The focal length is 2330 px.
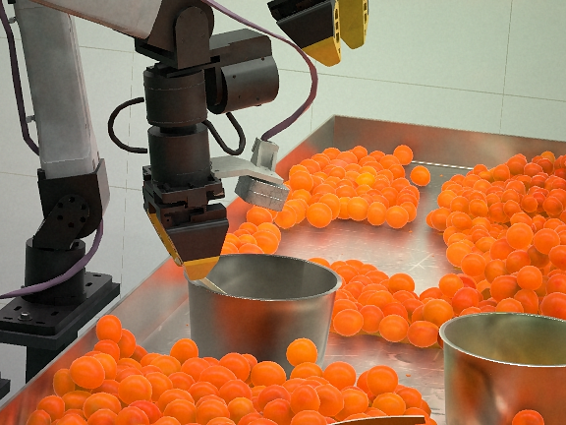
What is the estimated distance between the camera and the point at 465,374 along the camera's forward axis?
6.942ft

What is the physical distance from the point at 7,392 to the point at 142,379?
200 mm

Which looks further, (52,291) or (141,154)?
(141,154)

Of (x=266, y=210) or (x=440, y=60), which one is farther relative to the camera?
(x=440, y=60)

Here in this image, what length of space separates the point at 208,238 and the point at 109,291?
1.142 feet

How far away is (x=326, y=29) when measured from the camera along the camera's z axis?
2.26 m

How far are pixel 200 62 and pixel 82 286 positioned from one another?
0.38 meters

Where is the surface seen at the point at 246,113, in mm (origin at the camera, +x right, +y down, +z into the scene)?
(-64, -170, 4013)

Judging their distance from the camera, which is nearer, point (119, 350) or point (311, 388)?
point (311, 388)

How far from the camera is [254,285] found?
2367mm

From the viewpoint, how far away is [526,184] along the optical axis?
292.8 centimetres

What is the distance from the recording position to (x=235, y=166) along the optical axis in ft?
7.23

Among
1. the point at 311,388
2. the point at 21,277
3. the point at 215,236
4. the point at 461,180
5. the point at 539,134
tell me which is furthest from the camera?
the point at 21,277

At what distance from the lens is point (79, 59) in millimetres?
2373

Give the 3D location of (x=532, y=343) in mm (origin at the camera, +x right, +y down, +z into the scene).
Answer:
(238, 125, 2229)

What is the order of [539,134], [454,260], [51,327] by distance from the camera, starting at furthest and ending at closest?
[539,134]
[454,260]
[51,327]

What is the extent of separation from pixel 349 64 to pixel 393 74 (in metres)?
0.08

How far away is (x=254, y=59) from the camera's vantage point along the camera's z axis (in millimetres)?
2200

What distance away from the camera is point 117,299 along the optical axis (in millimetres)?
4151

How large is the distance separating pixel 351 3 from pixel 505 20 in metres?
1.52

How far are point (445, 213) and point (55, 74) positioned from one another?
630 mm

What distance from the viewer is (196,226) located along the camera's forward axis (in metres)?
2.17

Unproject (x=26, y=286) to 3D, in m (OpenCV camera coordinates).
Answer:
(-0.268, 0.077, 2.425)
